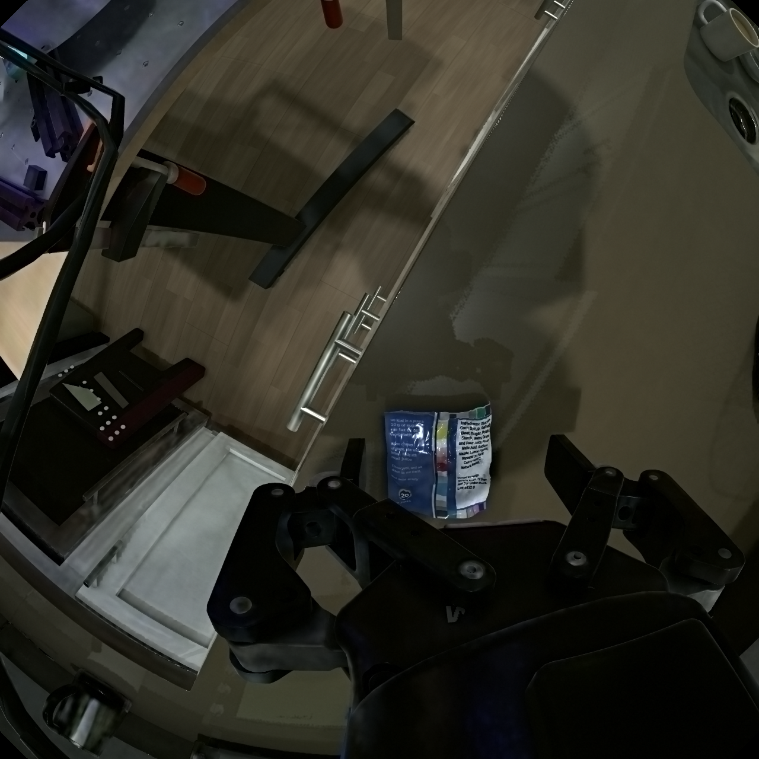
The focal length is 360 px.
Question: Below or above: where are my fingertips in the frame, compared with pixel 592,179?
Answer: In the frame, the fingertips are below pixel 592,179.

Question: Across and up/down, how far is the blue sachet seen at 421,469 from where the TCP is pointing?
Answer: The lateral and vertical move bringing the gripper in line with the blue sachet seen at 421,469 is 1.3 cm left and 3.1 cm down.

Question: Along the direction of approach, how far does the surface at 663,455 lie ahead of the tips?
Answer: The forward offset of the surface at 663,455 from the gripper's fingertips along the tool axis is 4.0 cm.

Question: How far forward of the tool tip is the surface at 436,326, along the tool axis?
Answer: For the fingertips to be even with the surface at 436,326, the arm must advance 3.6 cm.

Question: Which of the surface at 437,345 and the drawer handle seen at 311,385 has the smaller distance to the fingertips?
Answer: Of the surface at 437,345 and the drawer handle seen at 311,385, the manipulator's fingertips sit nearer to the surface at 437,345.

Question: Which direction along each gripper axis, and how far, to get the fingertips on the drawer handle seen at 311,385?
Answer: In the end effector's own frame, reaching the drawer handle seen at 311,385 takes a move of 10.7 cm left, 1.8 cm down and 15.3 cm forward.

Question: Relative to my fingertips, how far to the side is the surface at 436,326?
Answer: With respect to the gripper tips, the lateral displacement of the surface at 436,326 is 0.8 cm left.

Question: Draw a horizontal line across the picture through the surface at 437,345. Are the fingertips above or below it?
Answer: The fingertips appear below the surface at 437,345 in the picture.

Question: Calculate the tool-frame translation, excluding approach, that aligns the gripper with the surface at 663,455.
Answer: In the end effector's frame, pointing the fingers straight at the surface at 663,455 calls for a shift of 18.1 cm right and 3.8 cm down.

